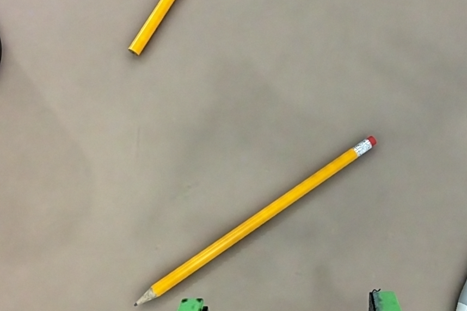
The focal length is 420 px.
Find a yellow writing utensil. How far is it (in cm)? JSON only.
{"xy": [208, 254], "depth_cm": 25.3}
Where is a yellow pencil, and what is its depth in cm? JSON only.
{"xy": [157, 18], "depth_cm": 28.1}
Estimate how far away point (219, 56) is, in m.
0.29
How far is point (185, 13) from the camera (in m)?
0.29
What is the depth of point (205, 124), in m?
0.28
